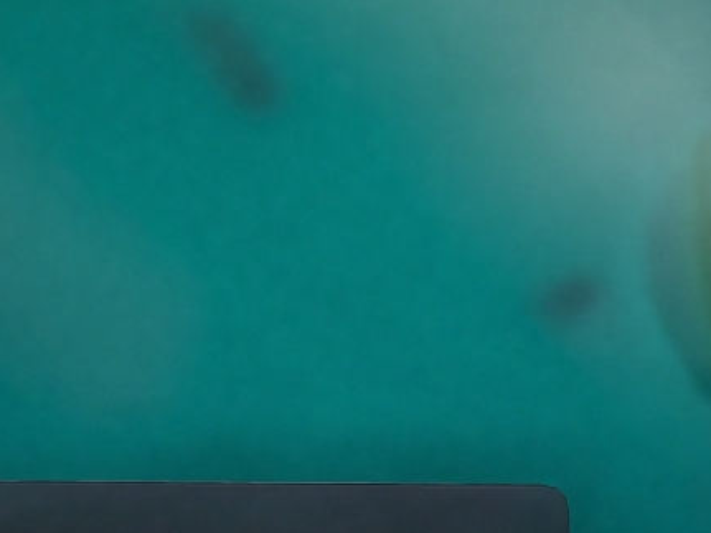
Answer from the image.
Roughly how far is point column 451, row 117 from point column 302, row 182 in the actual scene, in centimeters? Approx. 2.7 centimeters.
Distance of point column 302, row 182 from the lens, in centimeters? Approx. 16.0 centimeters.
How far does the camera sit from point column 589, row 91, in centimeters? Approx. 16.9 centimeters.
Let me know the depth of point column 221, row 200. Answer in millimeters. Approx. 158 millimeters.
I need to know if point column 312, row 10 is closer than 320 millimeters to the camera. Yes.
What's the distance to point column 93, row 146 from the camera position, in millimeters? Approx. 157 millimeters.
